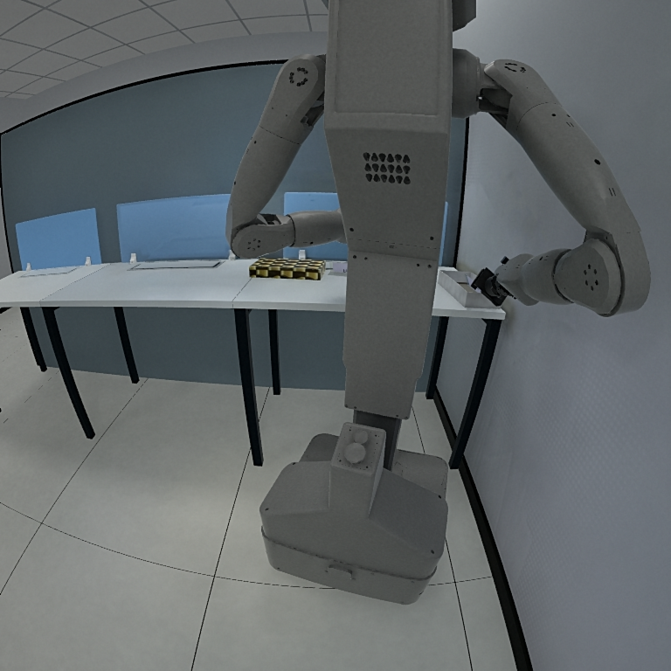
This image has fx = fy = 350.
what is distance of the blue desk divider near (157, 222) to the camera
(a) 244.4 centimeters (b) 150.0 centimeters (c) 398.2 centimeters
b
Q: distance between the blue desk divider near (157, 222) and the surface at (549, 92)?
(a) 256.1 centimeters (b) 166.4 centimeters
b
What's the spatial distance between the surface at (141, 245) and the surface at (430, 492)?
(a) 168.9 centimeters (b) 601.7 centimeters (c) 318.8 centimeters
a
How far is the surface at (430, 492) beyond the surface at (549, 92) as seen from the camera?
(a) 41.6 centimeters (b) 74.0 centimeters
a
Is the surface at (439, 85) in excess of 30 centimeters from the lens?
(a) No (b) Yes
b
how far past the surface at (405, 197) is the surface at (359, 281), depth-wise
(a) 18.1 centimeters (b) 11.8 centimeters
a
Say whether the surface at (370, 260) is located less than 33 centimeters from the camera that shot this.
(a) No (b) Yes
a
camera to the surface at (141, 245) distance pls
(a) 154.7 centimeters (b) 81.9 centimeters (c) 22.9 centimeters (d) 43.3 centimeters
a
